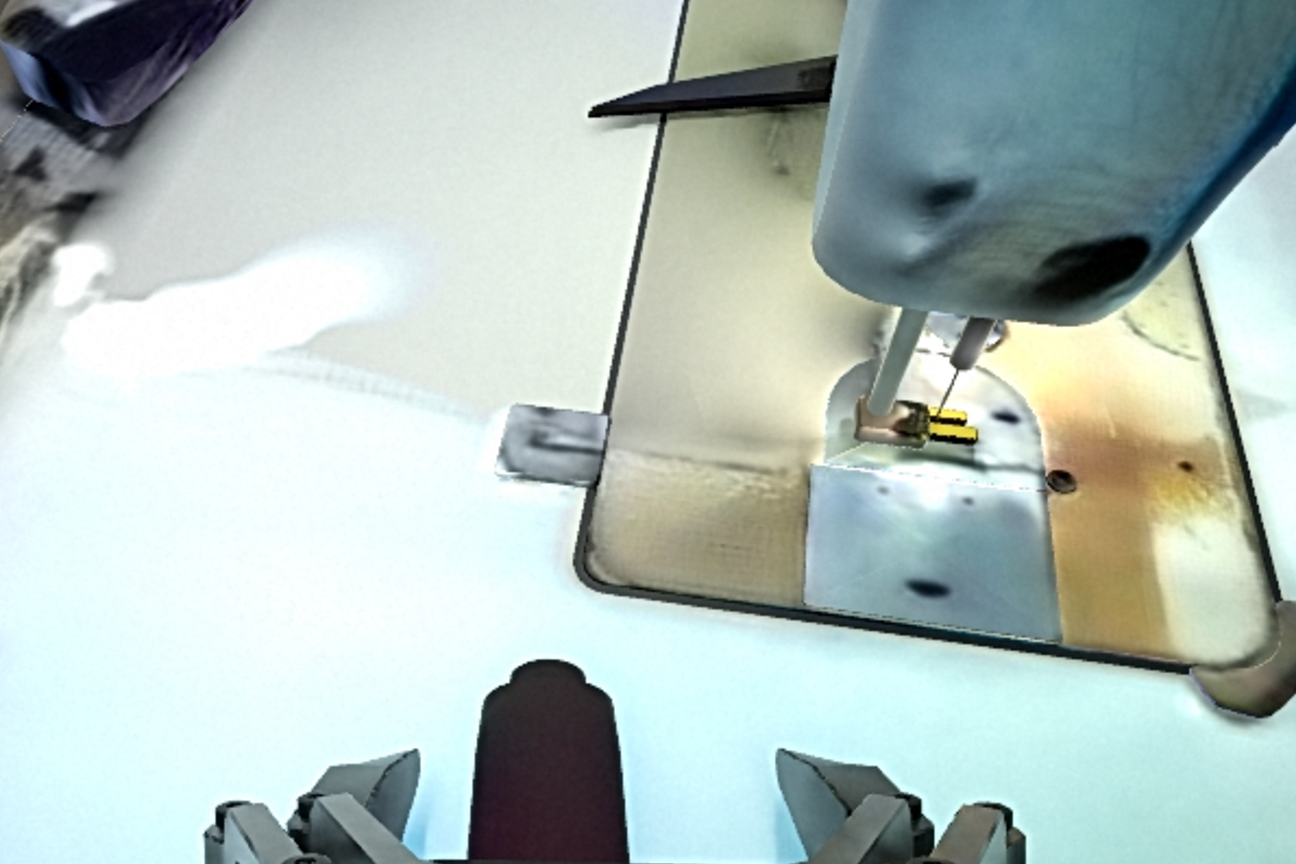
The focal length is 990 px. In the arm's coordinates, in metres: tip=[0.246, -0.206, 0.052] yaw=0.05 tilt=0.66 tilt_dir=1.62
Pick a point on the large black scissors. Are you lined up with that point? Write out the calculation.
Large black scissors: pixel (735, 94)
Where the gripper would land if it went straight down: (595, 770)
Gap right in the image: about 0.061 m
Gap up in the image: about 0.271 m
Image right, in the arm's axes = (cos(yaw), sin(yaw)) = (cos(0.05), sin(0.05)) = (0.999, 0.050)
Image up, in the arm's axes = (-sin(yaw), cos(yaw)) = (-0.050, 0.999)
Move = gap right * image right + gap up * image up = 0.061 * (0.999, 0.050) + 0.271 * (-0.050, 0.999) = (0.047, 0.274) m
Goal = tip + move = (0.246, -0.206) + (0.047, 0.274) = (0.293, 0.068) m
Distance to move = sqrt(0.047^2 + 0.274^2) = 0.278 m
Lined up (within 0.02 m)? 0.278 >= 0.02, so no
